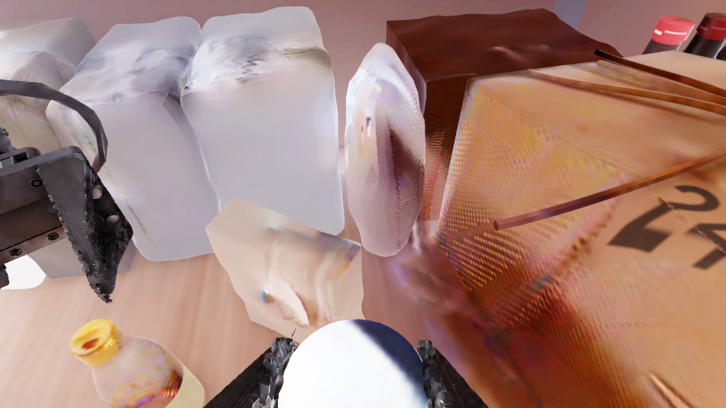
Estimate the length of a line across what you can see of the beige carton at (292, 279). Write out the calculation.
True span: about 17.2 cm
Opposite edges: (213, 249), (361, 305)
Span in pixels = sqrt((361 - 213)^2 + (305 - 249)^2) = 158 px
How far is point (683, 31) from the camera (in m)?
0.513
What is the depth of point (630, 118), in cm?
29.1
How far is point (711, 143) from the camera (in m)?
0.250
